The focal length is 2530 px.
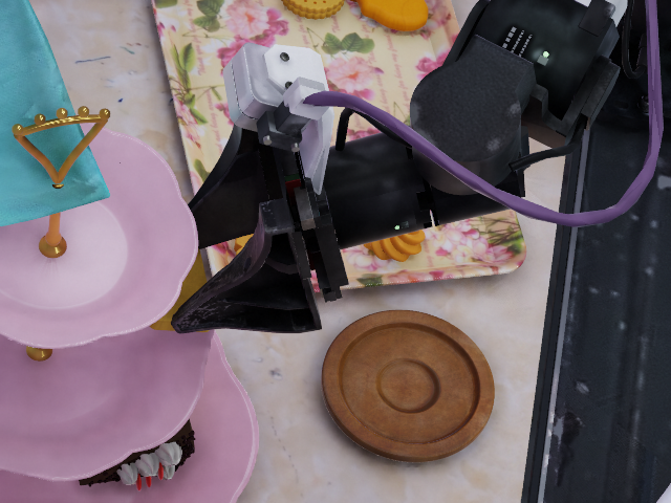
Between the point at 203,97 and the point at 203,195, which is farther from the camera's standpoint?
the point at 203,97

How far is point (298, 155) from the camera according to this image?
4.493 feet

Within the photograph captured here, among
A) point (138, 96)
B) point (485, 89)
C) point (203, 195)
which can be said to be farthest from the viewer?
point (138, 96)

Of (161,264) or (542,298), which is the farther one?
(542,298)

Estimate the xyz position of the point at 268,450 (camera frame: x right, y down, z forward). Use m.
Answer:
(-0.041, 0.124, 1.574)

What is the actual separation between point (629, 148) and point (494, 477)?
0.29 meters

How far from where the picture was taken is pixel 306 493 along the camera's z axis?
156.0 centimetres

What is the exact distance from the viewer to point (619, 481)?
1.60m

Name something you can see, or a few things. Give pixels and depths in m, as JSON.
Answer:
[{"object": "brown plate", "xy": [420, 401], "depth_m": 1.603}]

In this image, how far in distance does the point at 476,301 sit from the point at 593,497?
158 millimetres

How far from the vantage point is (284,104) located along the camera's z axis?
1.30 m

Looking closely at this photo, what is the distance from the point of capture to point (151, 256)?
1394 mm

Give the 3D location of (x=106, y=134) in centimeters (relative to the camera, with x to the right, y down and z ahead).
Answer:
(-12.9, -6.6, 142.3)

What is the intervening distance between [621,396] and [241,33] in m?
0.37

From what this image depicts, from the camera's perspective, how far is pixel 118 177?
1.42 m

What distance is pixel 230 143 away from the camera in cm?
141.3

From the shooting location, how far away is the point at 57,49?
1.73 m

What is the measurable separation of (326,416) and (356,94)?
0.26 meters
